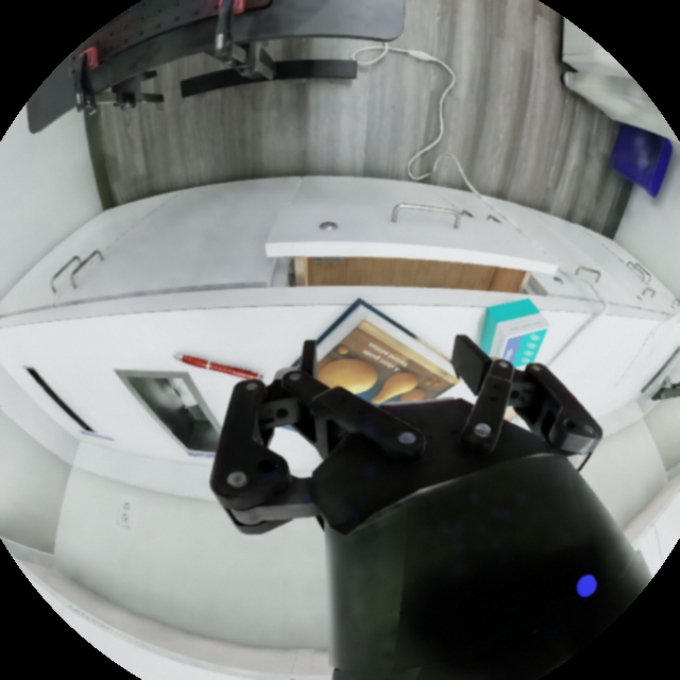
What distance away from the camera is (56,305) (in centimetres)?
30.1

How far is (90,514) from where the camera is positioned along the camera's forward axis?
0.487m

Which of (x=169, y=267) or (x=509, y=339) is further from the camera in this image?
(x=169, y=267)

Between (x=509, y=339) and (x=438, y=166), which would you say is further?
(x=438, y=166)

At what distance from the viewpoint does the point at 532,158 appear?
821 millimetres

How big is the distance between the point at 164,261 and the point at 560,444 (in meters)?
0.511

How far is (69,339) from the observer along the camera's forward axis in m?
0.298

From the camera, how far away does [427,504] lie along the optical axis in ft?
0.128

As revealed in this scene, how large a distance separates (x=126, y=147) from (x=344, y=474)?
54.28 inches

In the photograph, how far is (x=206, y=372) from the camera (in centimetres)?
37.0

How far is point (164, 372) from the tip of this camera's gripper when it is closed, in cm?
36.5

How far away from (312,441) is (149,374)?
1.306 feet

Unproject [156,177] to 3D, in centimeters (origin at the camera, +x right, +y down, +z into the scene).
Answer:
(-77.5, -68.5, 81.7)

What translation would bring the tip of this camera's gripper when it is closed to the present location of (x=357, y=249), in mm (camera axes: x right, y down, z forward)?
(-8, -108, 135)

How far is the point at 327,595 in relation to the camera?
0.141ft

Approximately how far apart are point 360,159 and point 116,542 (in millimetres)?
1580

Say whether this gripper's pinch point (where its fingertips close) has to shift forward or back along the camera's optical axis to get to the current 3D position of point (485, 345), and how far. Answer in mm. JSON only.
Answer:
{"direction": "forward", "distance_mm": 171}

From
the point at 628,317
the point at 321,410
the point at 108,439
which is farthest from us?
the point at 108,439

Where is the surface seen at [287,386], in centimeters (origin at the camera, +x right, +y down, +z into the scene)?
(-2.2, 1.9, 10.9)

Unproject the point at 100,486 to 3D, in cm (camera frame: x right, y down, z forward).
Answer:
(-81.9, 49.9, 57.0)

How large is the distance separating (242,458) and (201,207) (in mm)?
723

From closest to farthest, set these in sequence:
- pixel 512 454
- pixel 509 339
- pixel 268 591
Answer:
1. pixel 512 454
2. pixel 509 339
3. pixel 268 591

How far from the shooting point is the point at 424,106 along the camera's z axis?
28.37 inches

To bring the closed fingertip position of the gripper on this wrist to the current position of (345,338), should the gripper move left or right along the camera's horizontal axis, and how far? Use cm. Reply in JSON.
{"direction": "left", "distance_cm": 2.2}

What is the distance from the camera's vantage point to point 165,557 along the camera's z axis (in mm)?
474

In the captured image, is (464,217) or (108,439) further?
(108,439)

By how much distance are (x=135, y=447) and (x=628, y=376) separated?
5.393ft
